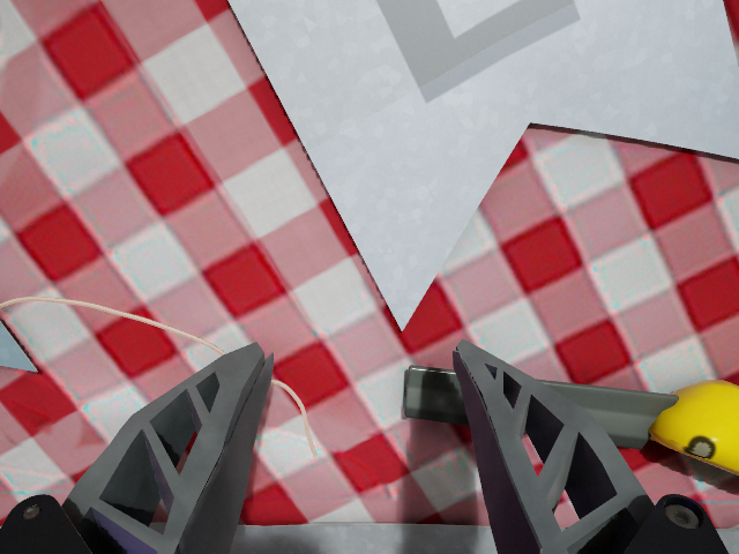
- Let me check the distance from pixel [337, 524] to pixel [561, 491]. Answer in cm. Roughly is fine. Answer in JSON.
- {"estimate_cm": 11}
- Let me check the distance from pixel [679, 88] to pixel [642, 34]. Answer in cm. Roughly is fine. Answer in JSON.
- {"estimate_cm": 2}
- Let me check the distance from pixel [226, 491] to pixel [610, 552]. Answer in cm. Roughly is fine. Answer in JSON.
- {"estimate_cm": 7}
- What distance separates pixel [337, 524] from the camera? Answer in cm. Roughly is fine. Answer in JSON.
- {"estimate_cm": 21}
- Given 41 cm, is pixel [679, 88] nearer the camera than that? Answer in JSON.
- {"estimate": true}
